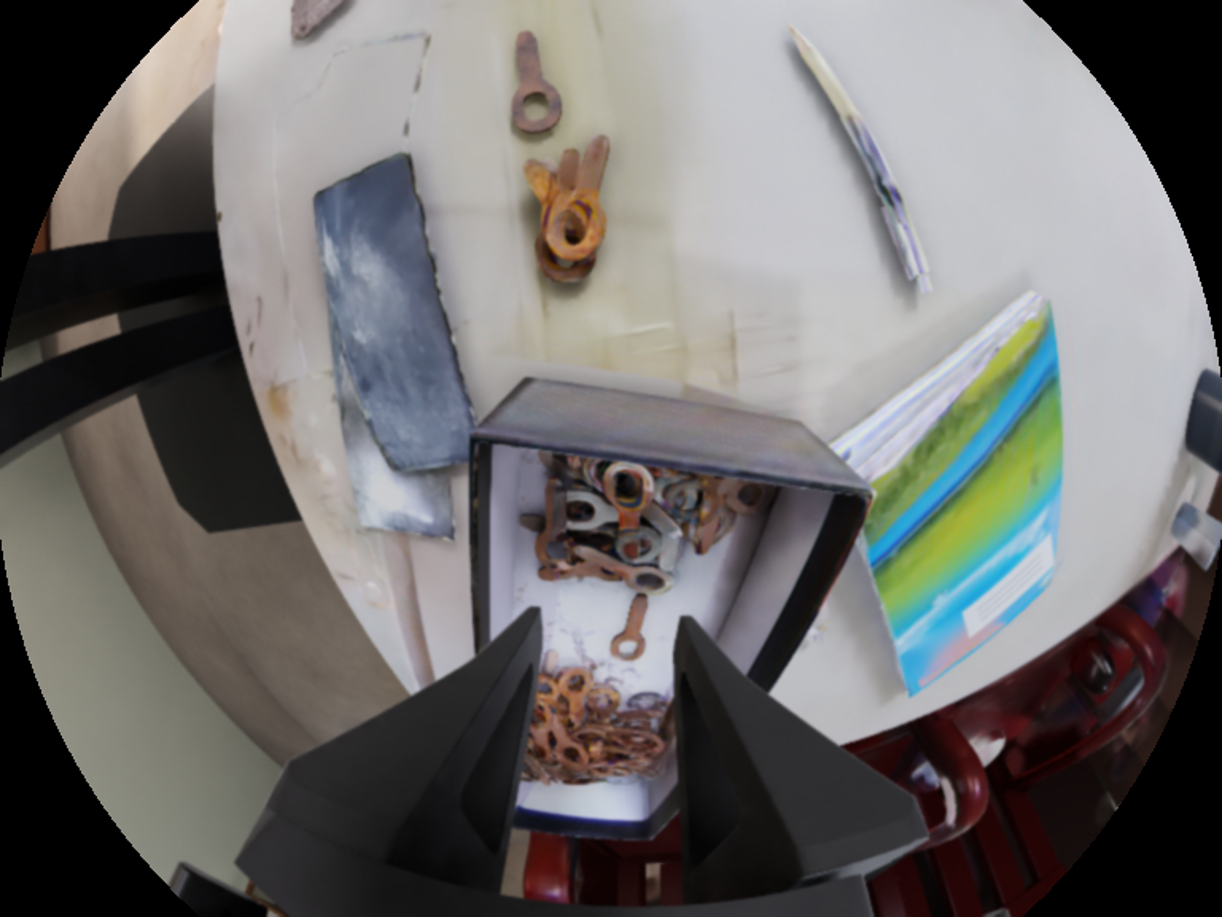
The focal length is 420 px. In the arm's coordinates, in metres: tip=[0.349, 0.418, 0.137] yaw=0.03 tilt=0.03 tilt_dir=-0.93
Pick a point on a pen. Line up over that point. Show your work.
Pen: pixel (893, 198)
Going straight down, the gripper lands at: (613, 499)
Gap right in the picture ≈ 0.109 m
Gap up in the picture ≈ 0.138 m
Picture right, in the arm's axes = (cos(yaw), sin(yaw)) = (cos(0.03), sin(0.03)) = (1.000, 0.030)
Picture up, in the arm's axes = (-sin(yaw), cos(yaw)) = (-0.030, 1.000)
Move = gap right × picture right + gap up × picture up = 0.109 × (1.000, 0.030) + 0.138 × (-0.030, 1.000) = (0.105, 0.141) m
Target = tip + move = (0.349, 0.418) + (0.105, 0.141) = (0.454, 0.559) m
Length of the move = √(0.105² + 0.141²) = 0.176 m
Lined up before the move (within 0.02 m)? 0.176 ≥ 0.02, so no
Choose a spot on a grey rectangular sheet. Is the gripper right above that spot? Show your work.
Grey rectangular sheet: pixel (431, 505)
Going straight down, the gripper lands at: (613, 499)
Gap right in the picture ≈ -0.088 m
Gap up in the picture ≈ -0.020 m
Picture right, in the arm's axes = (cos(yaw), sin(yaw)) = (cos(0.03), sin(0.03)) = (1.000, 0.030)
Picture up, in the arm's axes = (-sin(yaw), cos(yaw)) = (-0.030, 1.000)
Move = gap right × picture right + gap up × picture up = -0.088 × (1.000, 0.030) + (-0.020) × (-0.030, 1.000) = (-0.087, -0.023) m
Target = tip + move = (0.349, 0.418) + (-0.087, -0.023) = (0.262, 0.395) m
Length of the move = √((-0.087)² + (-0.023)²) = 0.090 m
Lined up (within 0.02 m)? 0.090 ≥ 0.02, so no
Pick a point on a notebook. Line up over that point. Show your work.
Notebook: pixel (968, 489)
Going straight down, the gripper lands at: (613, 499)
Gap right in the picture ≈ 0.185 m
Gap up in the picture ≈ 0.011 m
Picture right, in the arm's axes = (cos(yaw), sin(yaw)) = (cos(0.03), sin(0.03)) = (1.000, 0.030)
Picture up, in the arm's axes = (-sin(yaw), cos(yaw)) = (-0.030, 1.000)
Move = gap right × picture right + gap up × picture up = 0.185 × (1.000, 0.030) + 0.011 × (-0.030, 1.000) = (0.185, 0.017) m
Target = tip + move = (0.349, 0.418) + (0.185, 0.017) = (0.534, 0.435) m
Length of the move = √(0.185² + 0.017²) = 0.186 m
Lined up before the move (within 0.02 m)? 0.186 ≥ 0.02, so no
